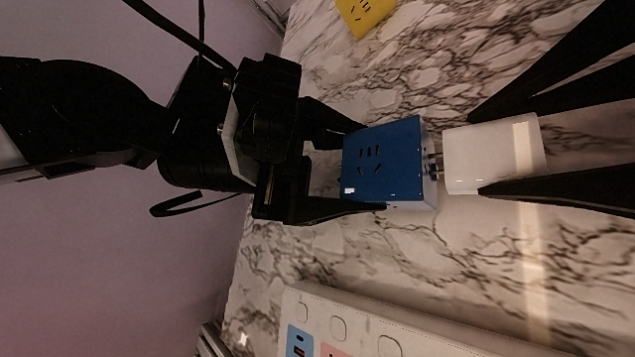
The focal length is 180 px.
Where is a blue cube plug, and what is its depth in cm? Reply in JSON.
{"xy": [381, 169], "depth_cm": 12.8}
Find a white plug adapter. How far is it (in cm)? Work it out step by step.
Pixel: (461, 152)
Edge pixels: (478, 123), (491, 183)
Span in pixels = √((491 − 478)² + (183 − 123)²) = 61 px
Real span ≈ 3.8 cm
Distance = focal length × real span ÷ span in pixels = 180 × 3.8 ÷ 61 = 11.2 cm
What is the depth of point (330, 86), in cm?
27.6
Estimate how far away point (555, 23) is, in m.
0.133
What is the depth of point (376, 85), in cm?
22.3
